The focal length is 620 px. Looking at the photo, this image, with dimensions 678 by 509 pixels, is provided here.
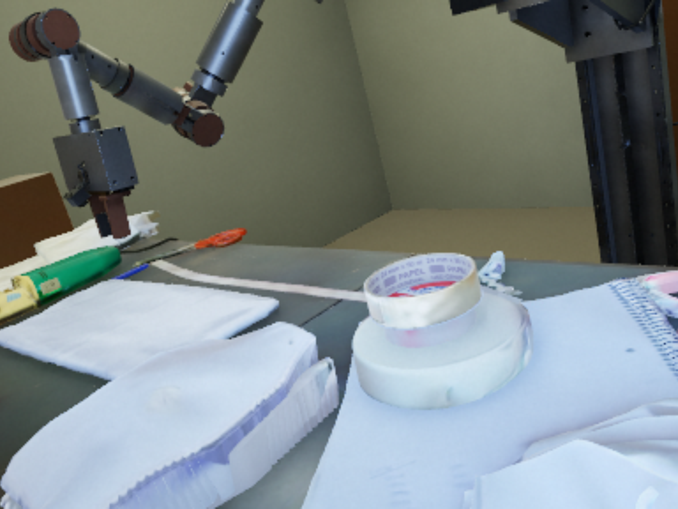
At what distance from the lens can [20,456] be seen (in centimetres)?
40.3

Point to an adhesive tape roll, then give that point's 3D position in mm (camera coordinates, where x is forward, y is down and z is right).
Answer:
(375, 290), at (459, 27, 27)

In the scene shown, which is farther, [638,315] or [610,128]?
[610,128]

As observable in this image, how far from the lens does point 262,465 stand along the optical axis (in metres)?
0.393

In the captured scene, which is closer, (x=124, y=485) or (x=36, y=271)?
(x=124, y=485)

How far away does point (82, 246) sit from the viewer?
1.134 metres

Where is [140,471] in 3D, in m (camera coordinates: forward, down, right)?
(0.344, 0.121, -0.111)

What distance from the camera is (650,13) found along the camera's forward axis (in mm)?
991

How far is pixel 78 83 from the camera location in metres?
0.849

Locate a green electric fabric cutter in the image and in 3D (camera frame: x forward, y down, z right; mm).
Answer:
(73, 267), at (959, 21, -414)

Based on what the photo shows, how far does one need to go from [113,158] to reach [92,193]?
8.5cm

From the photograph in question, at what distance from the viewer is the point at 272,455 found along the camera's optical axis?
40.2cm

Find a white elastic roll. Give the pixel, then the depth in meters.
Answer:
(475,375), 0.391 meters

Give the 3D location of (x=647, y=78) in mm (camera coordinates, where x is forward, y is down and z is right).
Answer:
(1083, -305, 535)

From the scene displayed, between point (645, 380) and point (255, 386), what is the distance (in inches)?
9.45

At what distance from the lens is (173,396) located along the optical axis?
39.7 centimetres

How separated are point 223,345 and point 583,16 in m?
0.899

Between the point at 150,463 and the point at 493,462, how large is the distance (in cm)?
19.1

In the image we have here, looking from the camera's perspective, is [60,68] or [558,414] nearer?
[558,414]

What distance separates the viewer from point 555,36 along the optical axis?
1.021 m
